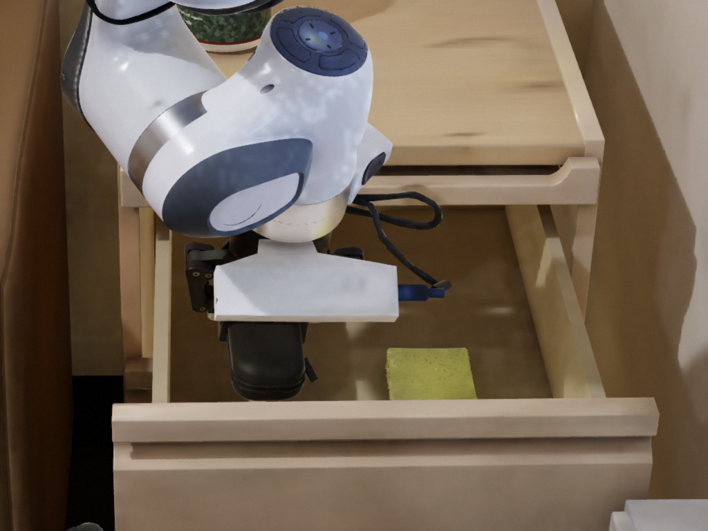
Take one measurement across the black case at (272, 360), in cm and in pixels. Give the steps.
Actual size: about 6.5 cm
Endpoints: (229, 360), (309, 360)
Apparent size = 309 - 229 = 80 px
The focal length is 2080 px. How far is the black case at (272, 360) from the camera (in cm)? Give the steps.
Distance = focal length * actual size / apparent size = 2080 * 6.5 / 80 = 169.0 cm
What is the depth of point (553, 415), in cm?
147.4
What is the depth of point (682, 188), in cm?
184.7
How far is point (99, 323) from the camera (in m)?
2.42
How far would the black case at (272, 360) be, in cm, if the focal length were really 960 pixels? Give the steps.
Distance = focal length * actual size / apparent size = 960 * 6.5 / 80 = 78.0 cm
